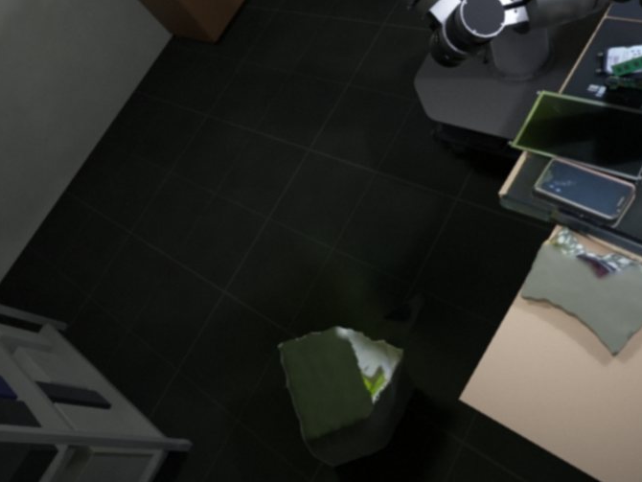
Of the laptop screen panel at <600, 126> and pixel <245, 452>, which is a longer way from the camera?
pixel <245, 452>

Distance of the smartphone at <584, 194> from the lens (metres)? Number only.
0.95

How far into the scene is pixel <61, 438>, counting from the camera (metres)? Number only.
1.50

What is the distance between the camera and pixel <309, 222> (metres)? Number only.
2.14

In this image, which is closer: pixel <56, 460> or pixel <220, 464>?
pixel <56, 460>

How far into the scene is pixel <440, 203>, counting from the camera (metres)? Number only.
1.91

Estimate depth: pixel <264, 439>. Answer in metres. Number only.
1.87

